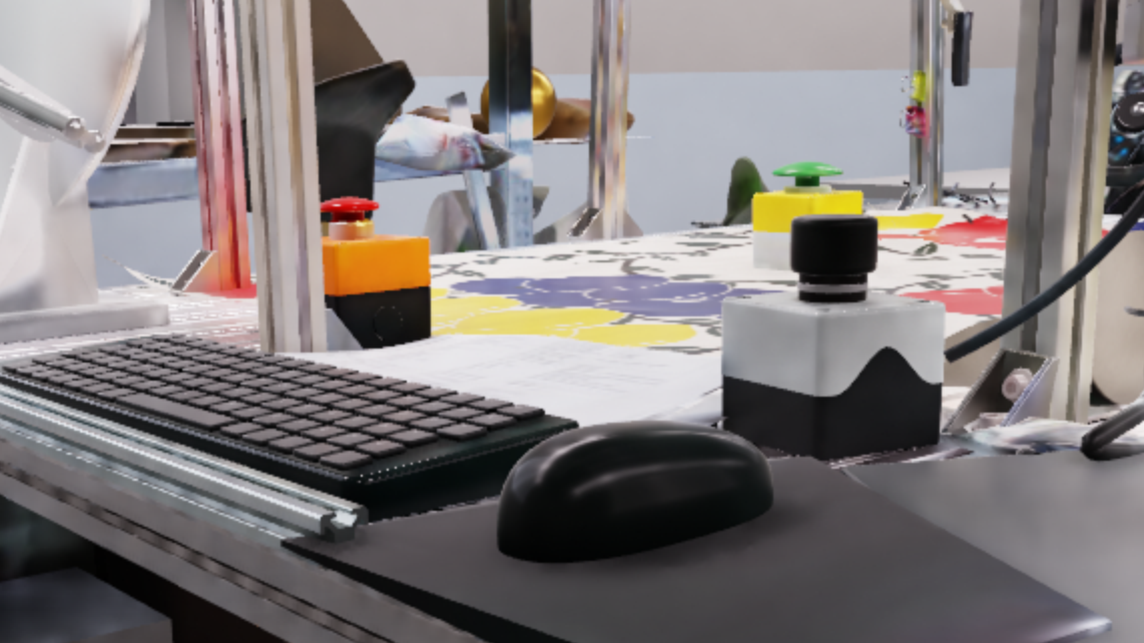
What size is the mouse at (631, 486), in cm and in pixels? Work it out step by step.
Physical span: about 9.6 cm
Endpoints: (499, 506), (771, 467)
Span in the image = sqrt((771 - 499)^2 + (506 - 467)^2) = 275 px
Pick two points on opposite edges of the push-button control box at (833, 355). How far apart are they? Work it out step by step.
Physical span: about 10.5 cm
Endpoints: (833, 214), (833, 460)
Span in the image = 460 - 214 = 246 px
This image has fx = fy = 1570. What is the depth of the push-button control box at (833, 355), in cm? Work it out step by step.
Distance = focal length * physical span / span in the image = 1570 * 10.5 / 246 = 67.0 cm
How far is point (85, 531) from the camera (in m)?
0.88
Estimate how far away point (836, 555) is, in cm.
47.7
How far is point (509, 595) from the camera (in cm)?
46.6
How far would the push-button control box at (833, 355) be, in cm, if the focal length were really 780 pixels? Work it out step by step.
Distance = focal length * physical span / span in the image = 780 * 10.5 / 246 = 33.3 cm
